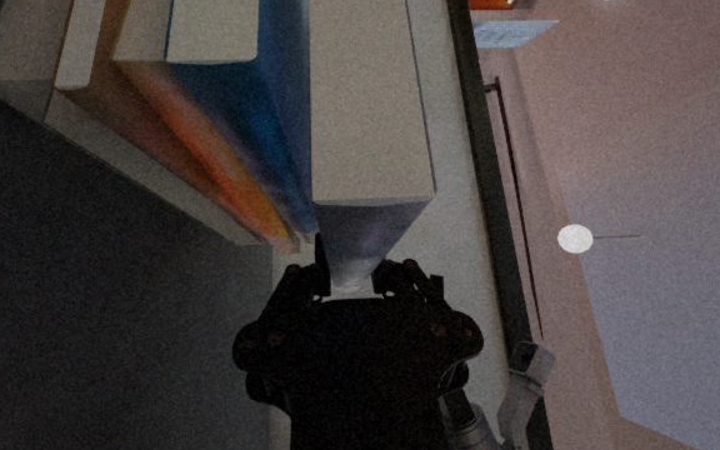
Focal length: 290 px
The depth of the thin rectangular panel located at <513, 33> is 73 centimeters.
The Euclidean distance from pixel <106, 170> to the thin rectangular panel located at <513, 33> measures 90 centimeters.
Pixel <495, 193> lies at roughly 55 centimeters from the camera.
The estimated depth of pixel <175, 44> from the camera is 6 centimeters.
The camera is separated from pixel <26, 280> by 10 centimeters.
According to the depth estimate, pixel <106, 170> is 14 centimeters from the camera.
